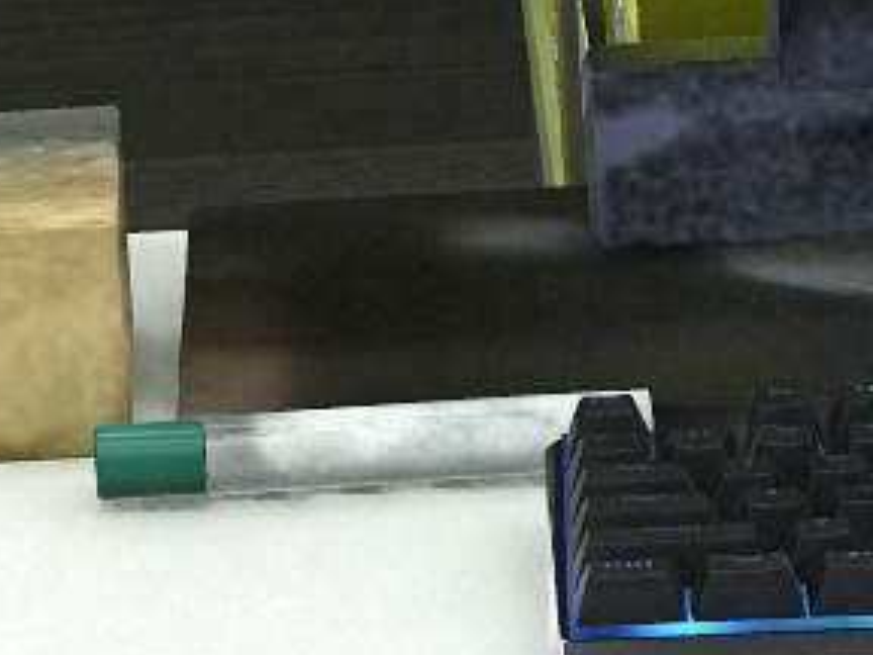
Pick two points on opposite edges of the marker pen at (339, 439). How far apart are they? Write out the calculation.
True size ≈ 1.7 cm
Edge pixels: (337, 409), (342, 484)
Size in pixels = sqrt((342 - 337)^2 + (484 - 409)^2) = 75 px
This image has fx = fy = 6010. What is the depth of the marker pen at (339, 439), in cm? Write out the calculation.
Depth = focal length * true size / size in pixels = 6010 * 1.7 / 75 = 136.2 cm
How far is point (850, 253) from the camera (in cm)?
149.2
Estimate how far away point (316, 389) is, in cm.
141.3
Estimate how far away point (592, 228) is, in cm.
151.0
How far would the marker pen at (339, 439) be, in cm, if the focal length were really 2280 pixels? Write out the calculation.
Depth = focal length * true size / size in pixels = 2280 * 1.7 / 75 = 51.7 cm
